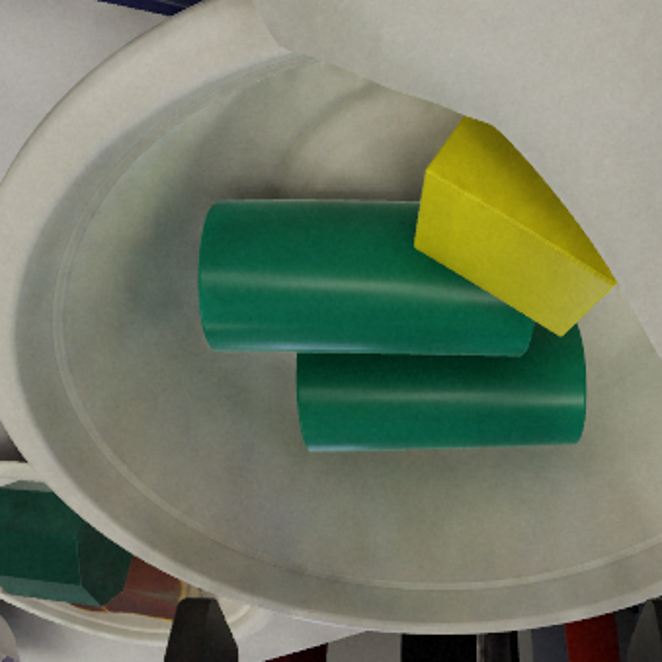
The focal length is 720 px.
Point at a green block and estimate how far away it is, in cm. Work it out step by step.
Pixel: (311, 284)
Endpoints: (365, 353), (367, 201)
Span in the image = √((367 - 365)² + (353 - 201)²) = 152 px
Actual span ≈ 2.8 cm
Distance from the camera = focal length × actual span / span in the image = 720 × 2.8 / 152 = 13.3 cm
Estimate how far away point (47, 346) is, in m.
0.103
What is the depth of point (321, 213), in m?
0.124
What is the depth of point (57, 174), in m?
0.072
